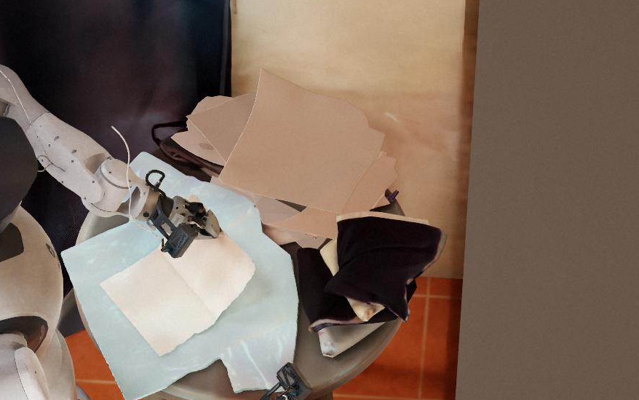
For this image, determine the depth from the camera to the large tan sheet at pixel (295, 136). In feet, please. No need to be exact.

15

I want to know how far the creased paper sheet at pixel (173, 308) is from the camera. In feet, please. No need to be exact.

14

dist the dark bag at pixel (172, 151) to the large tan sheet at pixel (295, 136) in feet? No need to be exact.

1

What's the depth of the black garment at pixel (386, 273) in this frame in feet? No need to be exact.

14

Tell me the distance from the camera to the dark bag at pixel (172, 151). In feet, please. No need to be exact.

15

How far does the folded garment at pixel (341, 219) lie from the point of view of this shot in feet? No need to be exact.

14

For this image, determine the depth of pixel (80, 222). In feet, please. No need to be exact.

16

